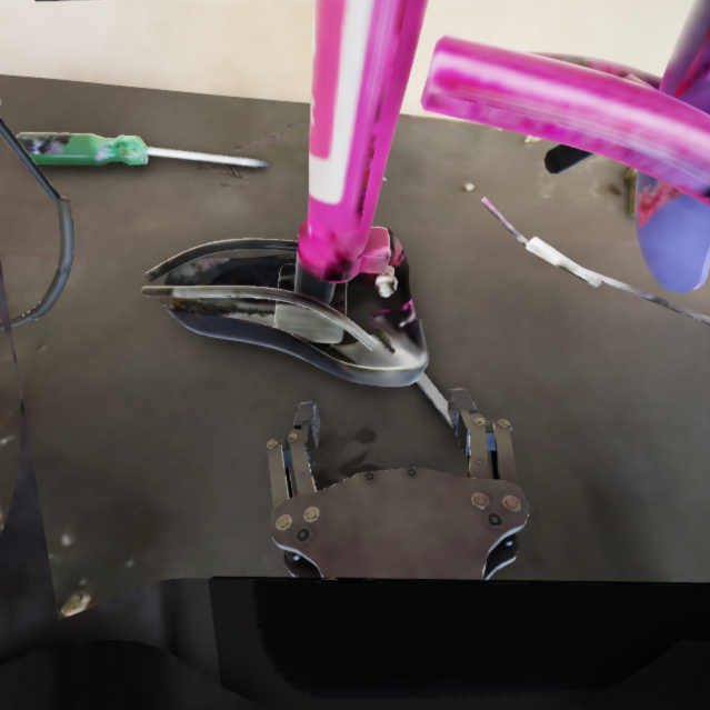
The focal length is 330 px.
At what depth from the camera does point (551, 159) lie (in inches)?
6.28

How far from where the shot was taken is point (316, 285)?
16.7cm

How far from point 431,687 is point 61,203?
194 mm

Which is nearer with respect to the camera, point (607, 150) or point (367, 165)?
point (607, 150)

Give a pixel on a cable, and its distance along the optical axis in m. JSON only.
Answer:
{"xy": [68, 227], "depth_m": 0.144}

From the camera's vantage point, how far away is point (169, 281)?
0.670ft

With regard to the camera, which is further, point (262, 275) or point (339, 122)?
point (262, 275)

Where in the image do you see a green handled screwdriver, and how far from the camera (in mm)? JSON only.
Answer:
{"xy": [97, 149], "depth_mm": 259}

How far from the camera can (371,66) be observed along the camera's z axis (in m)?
0.083

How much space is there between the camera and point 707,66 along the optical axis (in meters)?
0.092

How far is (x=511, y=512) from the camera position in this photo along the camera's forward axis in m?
0.108

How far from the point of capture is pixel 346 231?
13.5 centimetres

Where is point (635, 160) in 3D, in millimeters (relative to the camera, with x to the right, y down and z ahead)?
(76, -53, 88)

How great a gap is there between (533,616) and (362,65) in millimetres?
110

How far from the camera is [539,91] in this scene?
8.0 centimetres

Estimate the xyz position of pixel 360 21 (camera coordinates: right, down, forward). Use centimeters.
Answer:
(0.1, -7.8, 7.6)

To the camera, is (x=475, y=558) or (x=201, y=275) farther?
(x=201, y=275)

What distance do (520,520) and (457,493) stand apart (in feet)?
0.068

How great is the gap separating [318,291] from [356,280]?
68mm
